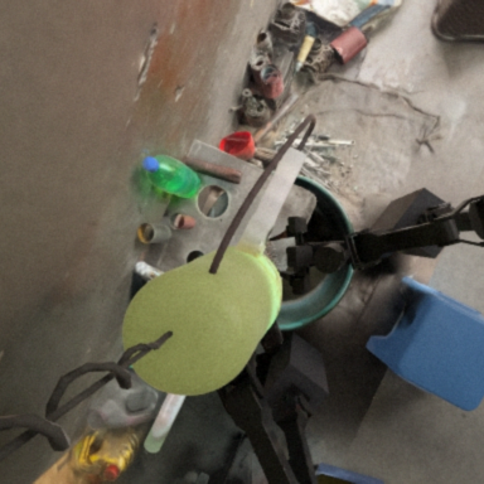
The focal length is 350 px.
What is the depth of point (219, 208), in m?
1.120
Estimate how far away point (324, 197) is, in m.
1.084
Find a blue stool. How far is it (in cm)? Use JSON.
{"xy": [468, 359], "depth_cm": 101.2}
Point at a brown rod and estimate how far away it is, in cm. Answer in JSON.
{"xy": [223, 172], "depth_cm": 98.3}
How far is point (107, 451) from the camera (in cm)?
112.8
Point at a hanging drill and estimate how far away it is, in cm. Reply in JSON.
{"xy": [179, 348], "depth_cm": 26.5}
